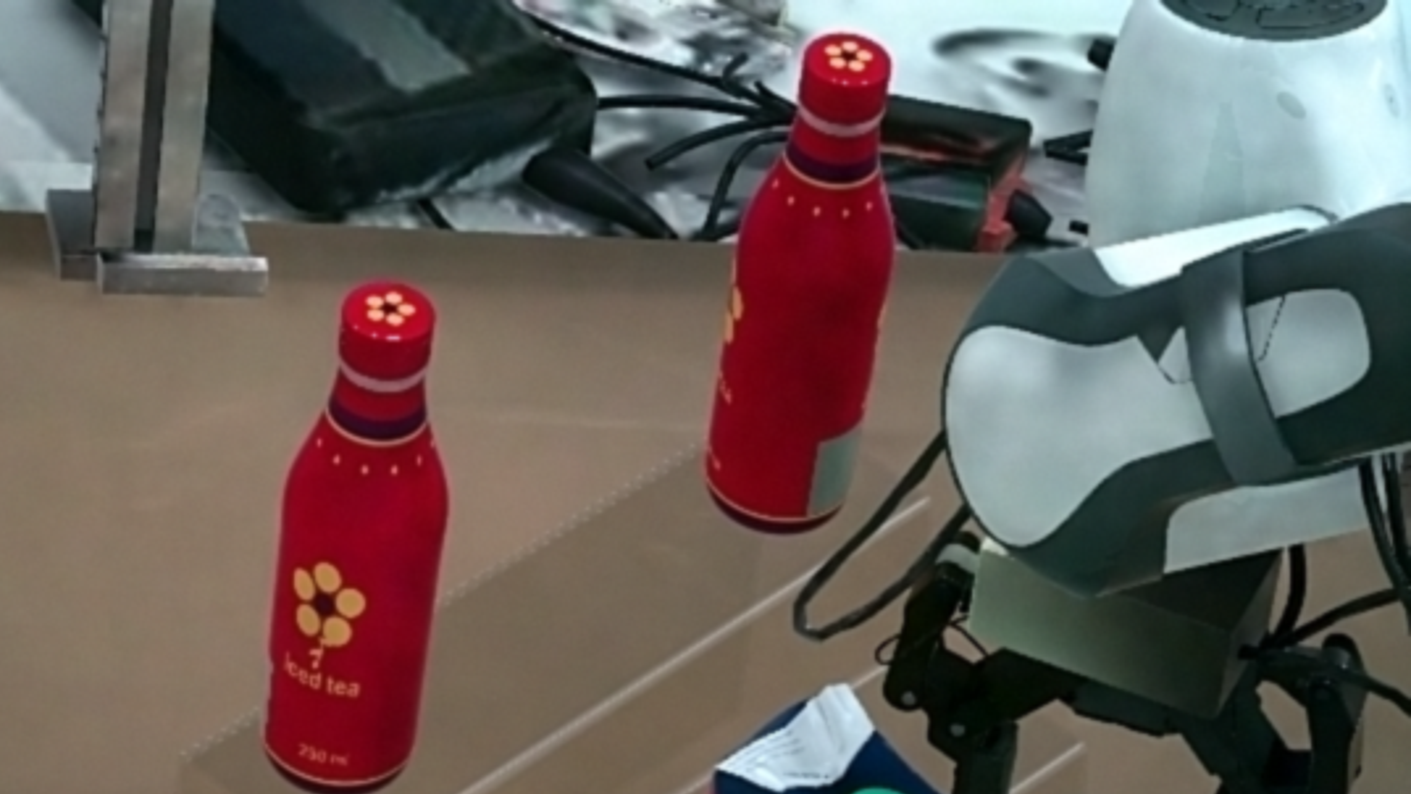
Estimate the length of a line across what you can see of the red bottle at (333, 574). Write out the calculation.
Actual span ≈ 5.0 cm
Endpoints: (276, 566), (436, 589)
Span in pixels = √((436 − 276)² + (589 − 566)²) = 162 px
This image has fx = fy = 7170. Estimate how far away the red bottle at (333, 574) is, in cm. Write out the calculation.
Distance = focal length × actual span / span in pixels = 7170 × 5.0 / 162 = 221.3 cm
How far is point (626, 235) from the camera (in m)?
2.782
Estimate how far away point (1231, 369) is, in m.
1.949
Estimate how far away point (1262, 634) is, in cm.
223.4
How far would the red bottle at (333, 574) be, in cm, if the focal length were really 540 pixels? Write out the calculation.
Distance = focal length × actual span / span in pixels = 540 × 5.0 / 162 = 16.7 cm
